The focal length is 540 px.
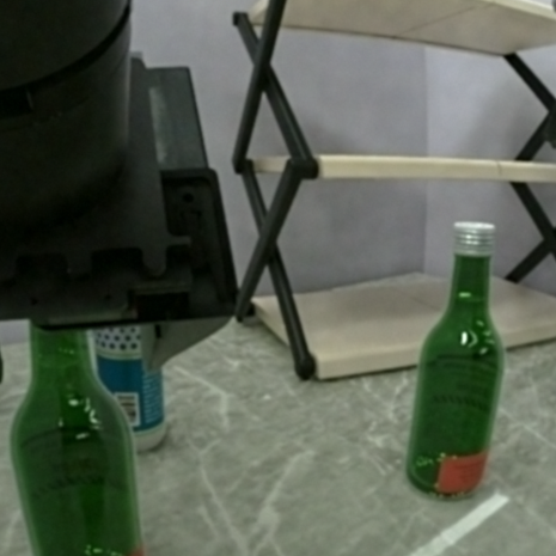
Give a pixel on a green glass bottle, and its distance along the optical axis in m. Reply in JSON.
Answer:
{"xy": [85, 535], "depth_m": 0.215}

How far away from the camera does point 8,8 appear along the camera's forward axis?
66mm

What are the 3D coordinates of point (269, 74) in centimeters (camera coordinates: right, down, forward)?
(-0.5, -22.9, 57.8)

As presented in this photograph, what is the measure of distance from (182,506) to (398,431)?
0.672 feet

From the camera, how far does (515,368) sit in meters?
0.584

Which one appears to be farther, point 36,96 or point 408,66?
point 408,66

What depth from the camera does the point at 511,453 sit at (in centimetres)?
40.5

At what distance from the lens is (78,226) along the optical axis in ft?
0.445

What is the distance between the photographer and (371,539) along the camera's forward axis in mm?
311

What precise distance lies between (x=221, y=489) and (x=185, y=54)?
1.934 feet

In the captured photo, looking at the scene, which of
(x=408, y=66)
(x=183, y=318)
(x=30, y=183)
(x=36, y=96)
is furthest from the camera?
(x=408, y=66)

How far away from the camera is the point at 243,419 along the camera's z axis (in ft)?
1.551

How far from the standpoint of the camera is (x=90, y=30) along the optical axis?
85 millimetres

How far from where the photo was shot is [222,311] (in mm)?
159

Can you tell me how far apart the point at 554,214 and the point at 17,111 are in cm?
95.8

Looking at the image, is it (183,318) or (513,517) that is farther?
(513,517)

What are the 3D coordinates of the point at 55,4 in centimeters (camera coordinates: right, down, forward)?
(-3.4, -4.4, 7.2)

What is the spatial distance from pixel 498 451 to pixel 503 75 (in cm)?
74.9
